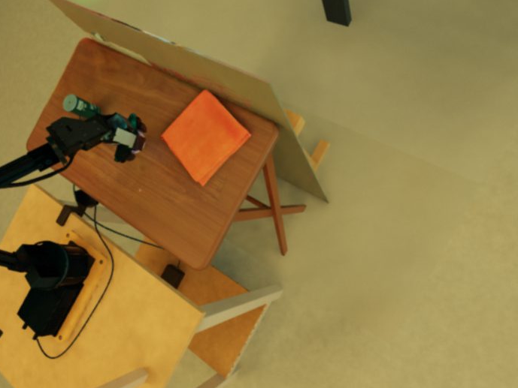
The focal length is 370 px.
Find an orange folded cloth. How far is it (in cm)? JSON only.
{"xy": [192, 145], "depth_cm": 76.4}
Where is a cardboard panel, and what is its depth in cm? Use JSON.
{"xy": [114, 34], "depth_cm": 78.1}
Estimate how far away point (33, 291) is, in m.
0.808
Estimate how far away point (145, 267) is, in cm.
79.0
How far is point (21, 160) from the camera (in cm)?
55.1
